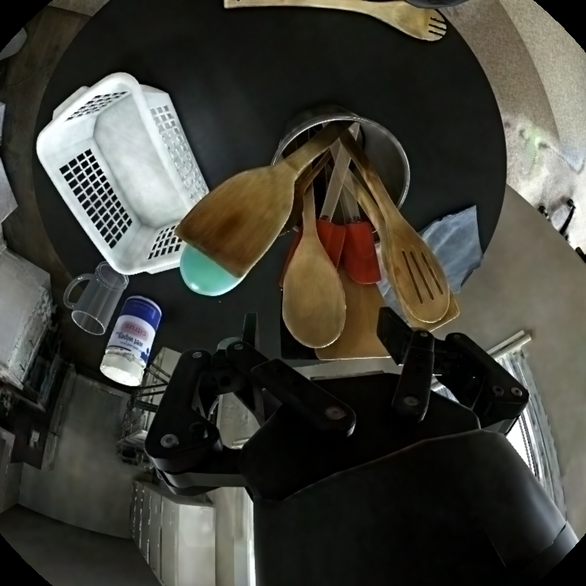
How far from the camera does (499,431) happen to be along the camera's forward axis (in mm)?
72

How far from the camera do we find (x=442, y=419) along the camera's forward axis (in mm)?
70

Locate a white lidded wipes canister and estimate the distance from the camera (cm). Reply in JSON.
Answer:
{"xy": [136, 324], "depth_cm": 54.2}

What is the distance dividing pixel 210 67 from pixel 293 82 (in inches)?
4.61

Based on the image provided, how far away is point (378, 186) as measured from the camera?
25.7 centimetres

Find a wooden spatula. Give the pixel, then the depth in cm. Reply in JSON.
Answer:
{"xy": [239, 209], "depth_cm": 17.7}

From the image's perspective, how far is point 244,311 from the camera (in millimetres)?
645

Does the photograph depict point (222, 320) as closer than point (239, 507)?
Yes

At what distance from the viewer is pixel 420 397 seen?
0.073 m

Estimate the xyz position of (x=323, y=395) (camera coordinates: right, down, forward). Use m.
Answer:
(0.010, 0.032, 0.077)

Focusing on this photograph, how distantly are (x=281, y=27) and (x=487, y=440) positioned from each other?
417 millimetres

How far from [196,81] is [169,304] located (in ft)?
1.692

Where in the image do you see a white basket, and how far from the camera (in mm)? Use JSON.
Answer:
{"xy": [146, 163], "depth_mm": 347}

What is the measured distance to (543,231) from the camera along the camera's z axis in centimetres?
65.0

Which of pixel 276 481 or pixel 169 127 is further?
pixel 169 127

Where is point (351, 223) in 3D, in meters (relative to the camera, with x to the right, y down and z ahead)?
(0.063, -0.076, 0.271)

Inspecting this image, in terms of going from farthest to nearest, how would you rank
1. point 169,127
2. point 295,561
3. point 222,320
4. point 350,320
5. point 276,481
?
point 222,320 → point 169,127 → point 350,320 → point 276,481 → point 295,561

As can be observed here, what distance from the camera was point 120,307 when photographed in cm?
62.8

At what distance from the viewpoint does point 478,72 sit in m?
0.225

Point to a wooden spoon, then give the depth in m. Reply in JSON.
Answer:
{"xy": [321, 294], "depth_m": 0.245}

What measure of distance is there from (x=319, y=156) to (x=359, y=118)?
113mm

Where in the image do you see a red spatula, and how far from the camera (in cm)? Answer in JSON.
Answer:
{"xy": [333, 239], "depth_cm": 26.2}

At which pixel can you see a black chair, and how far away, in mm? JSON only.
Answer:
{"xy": [151, 407], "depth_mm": 1061}
